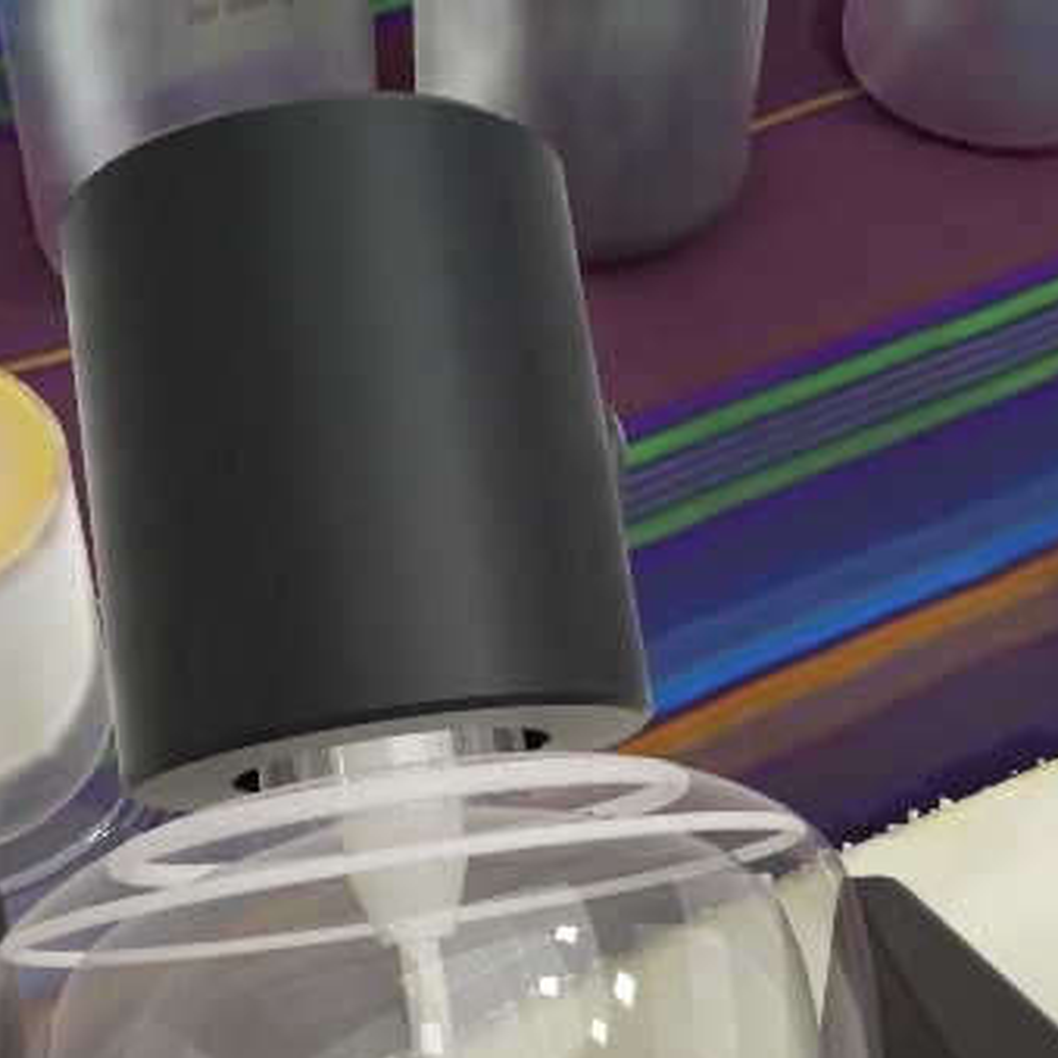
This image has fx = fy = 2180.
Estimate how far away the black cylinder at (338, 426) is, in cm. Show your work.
Actual size ~ 3.2 cm
Edge pixels: (290, 97), (385, 736)
Size in the image = sqrt((385 - 290)**2 + (736 - 97)**2) = 646 px
Depth = focal length * actual size / size in the image = 2180 * 3.2 / 646 = 10.8 cm
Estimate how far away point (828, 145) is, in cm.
35.7
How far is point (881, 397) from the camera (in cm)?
31.9
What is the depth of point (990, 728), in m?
0.281
